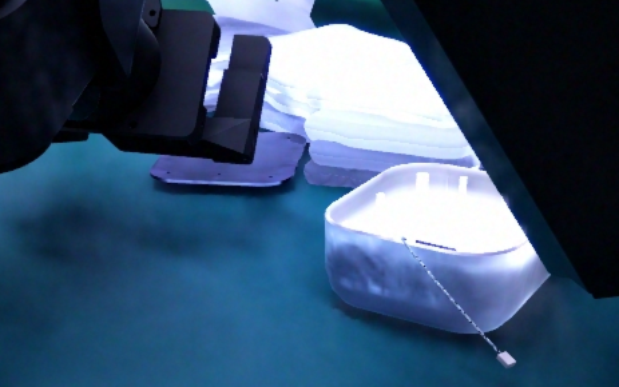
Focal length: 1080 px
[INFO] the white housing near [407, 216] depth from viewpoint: 55 cm
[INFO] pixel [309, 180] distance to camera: 63 cm
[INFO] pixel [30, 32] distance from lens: 39 cm
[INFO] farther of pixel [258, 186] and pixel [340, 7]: pixel [340, 7]
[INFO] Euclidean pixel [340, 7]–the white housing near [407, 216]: 68 cm
